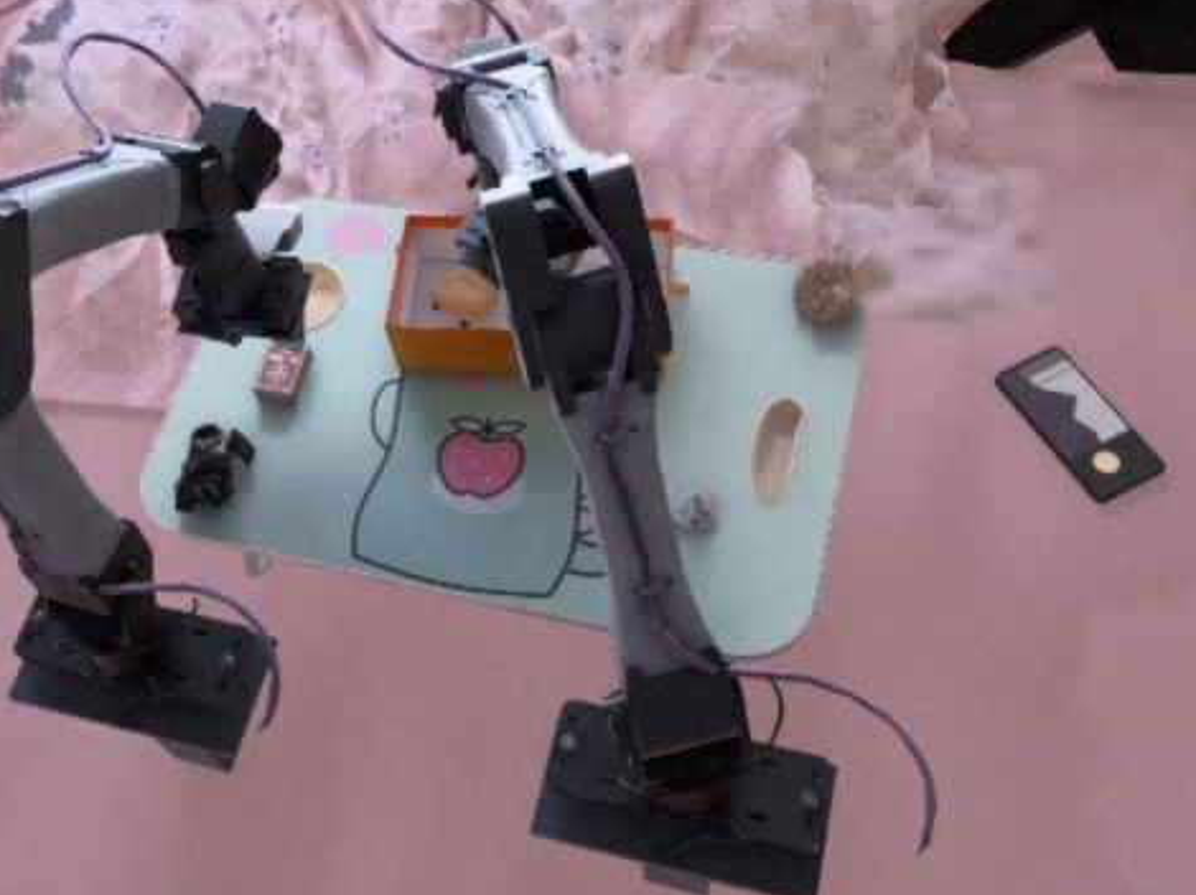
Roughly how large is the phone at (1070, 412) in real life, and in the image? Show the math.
True size ≈ 15.8 cm
Endpoints: (1025, 360), (1134, 487)
Apparent size = √((1134 − 1025)² + (487 − 360)²) = 167 px
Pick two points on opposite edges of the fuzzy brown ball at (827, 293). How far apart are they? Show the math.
True size ≈ 5.9 cm
Endpoints: (800, 267), (847, 313)
Apparent size = √((847 − 800)² + (313 − 267)²) = 66 px
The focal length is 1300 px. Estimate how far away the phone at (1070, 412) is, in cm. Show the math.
Distance = focal length × true size ÷ apparent size = 1300 × 15.8 ÷ 167 = 123.0 cm
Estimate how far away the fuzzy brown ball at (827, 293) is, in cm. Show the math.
Distance = focal length × true size ÷ apparent size = 1300 × 5.9 ÷ 66 = 116.2 cm
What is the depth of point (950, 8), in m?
1.502
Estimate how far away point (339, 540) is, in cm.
113.8
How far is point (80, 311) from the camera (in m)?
1.545
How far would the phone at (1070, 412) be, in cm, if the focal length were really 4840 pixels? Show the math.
Distance = focal length × true size ÷ apparent size = 4840 × 15.8 ÷ 167 = 457.9 cm
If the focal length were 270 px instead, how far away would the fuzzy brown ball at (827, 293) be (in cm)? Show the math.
Distance = focal length × true size ÷ apparent size = 270 × 5.9 ÷ 66 = 24.1 cm
